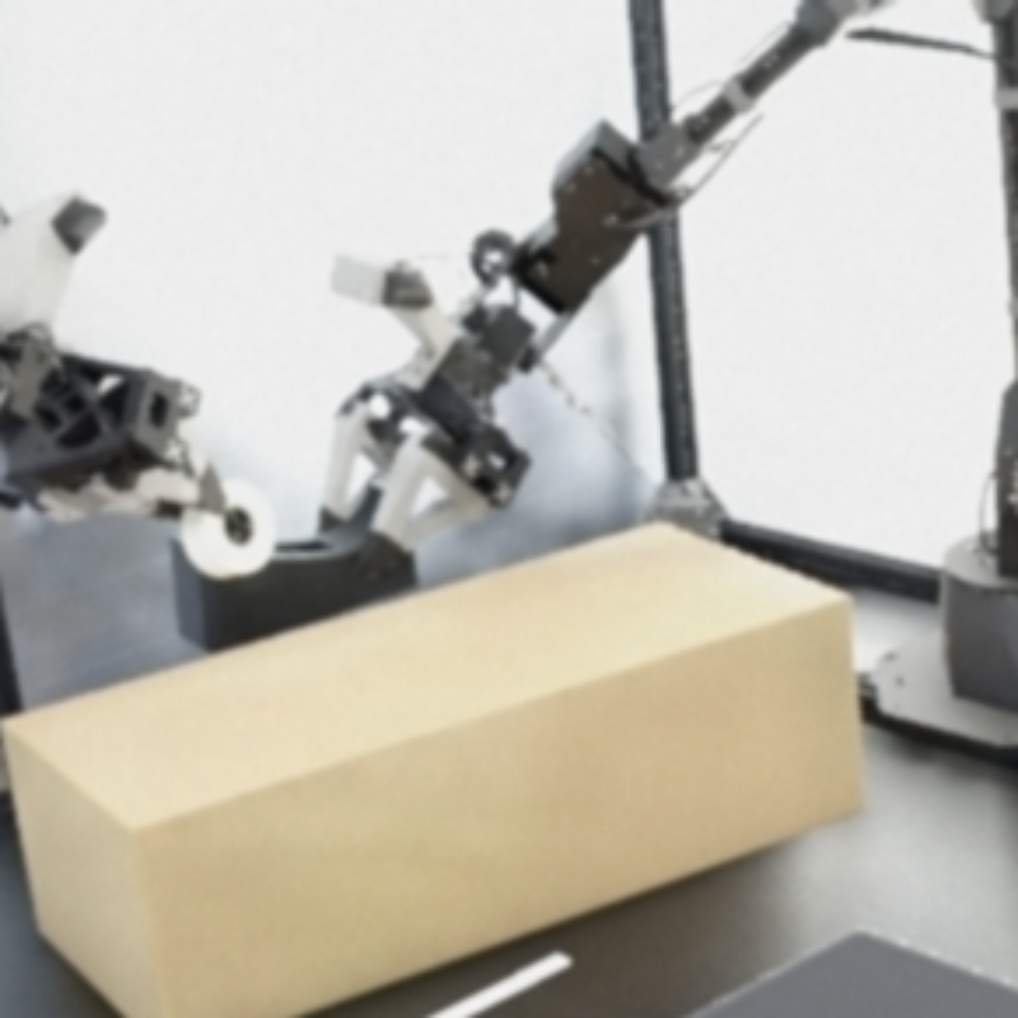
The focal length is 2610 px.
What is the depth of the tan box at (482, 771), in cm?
140.3
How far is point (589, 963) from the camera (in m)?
1.33
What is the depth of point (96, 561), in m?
1.65
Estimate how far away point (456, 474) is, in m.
1.54
